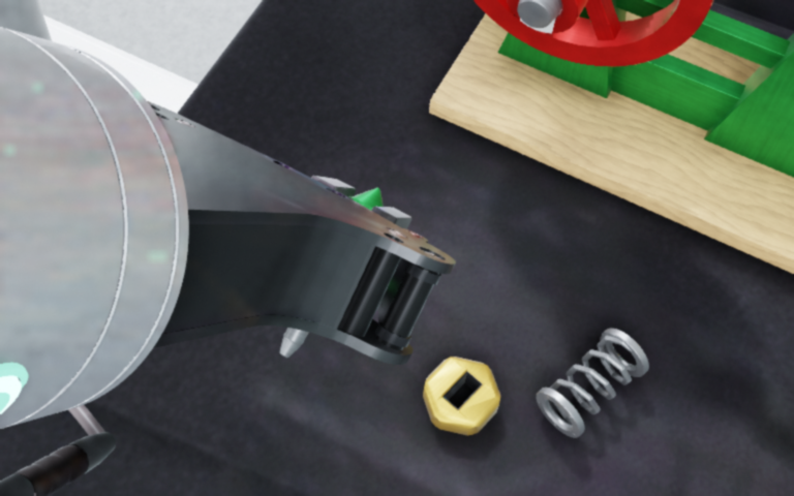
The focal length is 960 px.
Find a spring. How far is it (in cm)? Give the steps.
Pixel: (633, 346)
Edges: (575, 363), (610, 399)
Size in the image = √((610 - 575)² + (399 - 363)²) = 50 px
True size ≈ 1.9 cm
Distance = focal length · true size / size in the image = 960 · 1.9 / 50 = 36.5 cm
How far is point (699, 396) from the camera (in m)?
0.358
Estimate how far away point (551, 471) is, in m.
0.343
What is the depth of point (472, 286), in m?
0.377
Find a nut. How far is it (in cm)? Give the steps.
Pixel: (484, 407)
Edges: (424, 387), (499, 404)
Size in the image = √((499 - 424)² + (404 - 387)²) = 77 px
True size ≈ 2.8 cm
Distance = focal length · true size / size in the image = 960 · 2.8 / 77 = 34.9 cm
